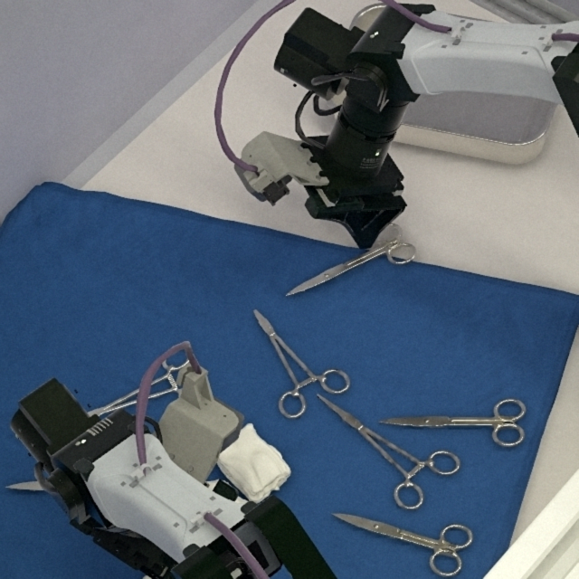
The distance from the camera to point [309, 396] comes out to 2.2 m.
The silver curved scissors at [373, 525] sit 2.1 m from the camera.
The vector from the silver curved scissors at [373, 525] to point [162, 73] has a length of 0.6 m.
The distance from the camera to point [162, 73] comes out to 2.4 m.
Seen from the camera, the silver clamp at [271, 333] lies at a depth of 2.2 m.
The camera is separated from point [536, 410] by 2.1 m.
